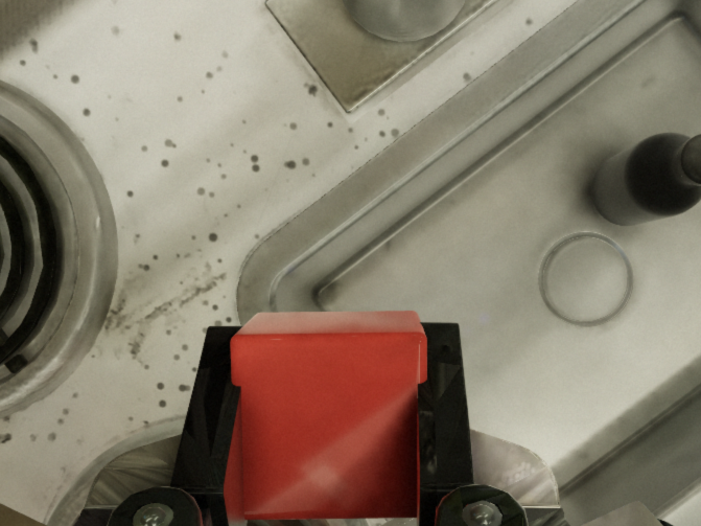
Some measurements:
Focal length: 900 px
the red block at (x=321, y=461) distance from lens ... 13.7 cm
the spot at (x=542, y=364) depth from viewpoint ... 40.2 cm
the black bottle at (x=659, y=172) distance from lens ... 32.0 cm
